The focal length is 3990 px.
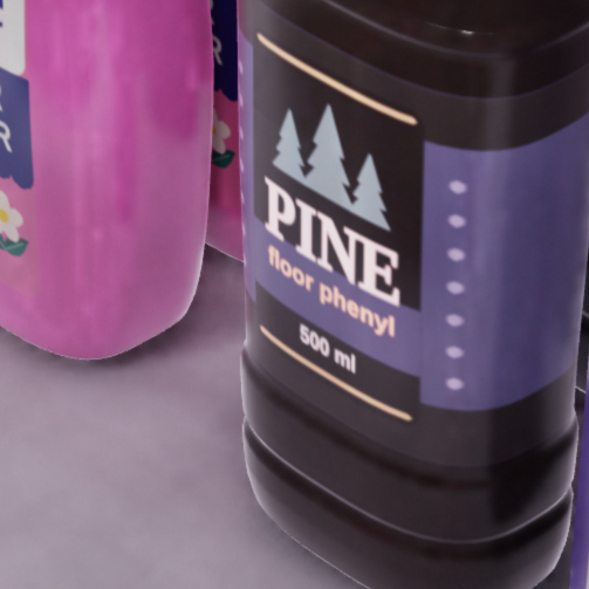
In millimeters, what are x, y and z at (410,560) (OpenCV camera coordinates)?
(21, 49, 730)

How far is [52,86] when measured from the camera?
76.1cm

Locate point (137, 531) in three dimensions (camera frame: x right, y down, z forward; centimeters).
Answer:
(-3.0, 4.5, 76.3)

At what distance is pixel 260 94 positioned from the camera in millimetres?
706

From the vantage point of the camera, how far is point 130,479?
30.54 inches

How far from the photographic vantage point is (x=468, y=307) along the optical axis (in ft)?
2.277

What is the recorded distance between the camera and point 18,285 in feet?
2.614

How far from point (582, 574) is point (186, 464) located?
4.25 inches

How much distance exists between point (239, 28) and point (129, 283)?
0.316 ft

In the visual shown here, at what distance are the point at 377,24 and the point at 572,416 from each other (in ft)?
0.319

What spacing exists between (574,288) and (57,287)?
127mm

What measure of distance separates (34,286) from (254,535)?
0.237 feet

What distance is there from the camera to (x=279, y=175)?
710 mm

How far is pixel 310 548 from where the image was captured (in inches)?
29.55

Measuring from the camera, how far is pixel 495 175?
67.8 cm

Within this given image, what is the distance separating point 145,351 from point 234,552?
67 millimetres

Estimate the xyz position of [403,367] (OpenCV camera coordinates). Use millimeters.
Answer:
(19, 13, 707)

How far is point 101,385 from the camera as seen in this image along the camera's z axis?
31.52 inches
